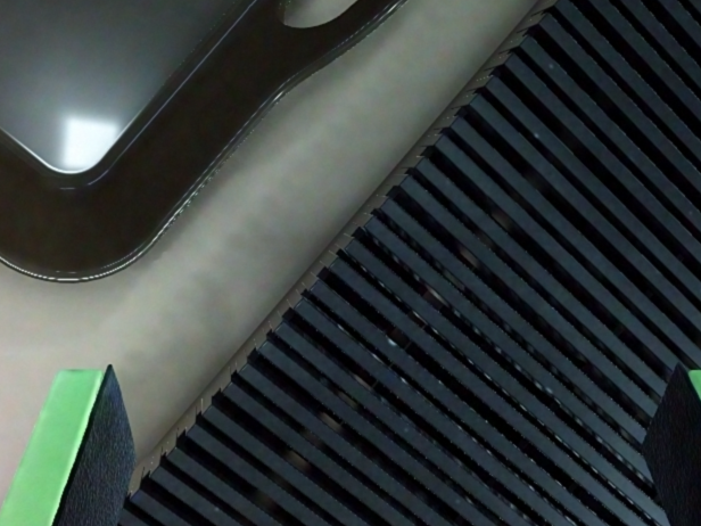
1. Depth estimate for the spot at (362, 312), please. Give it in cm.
Roughly 23.8 cm.
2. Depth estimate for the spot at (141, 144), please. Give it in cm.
Roughly 21.6 cm.
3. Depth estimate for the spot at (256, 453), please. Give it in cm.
Roughly 21.4 cm.
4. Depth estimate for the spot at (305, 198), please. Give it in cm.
Roughly 23.4 cm.
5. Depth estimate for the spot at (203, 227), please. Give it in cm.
Roughly 22.9 cm.
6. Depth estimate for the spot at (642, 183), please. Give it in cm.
Roughly 23.4 cm.
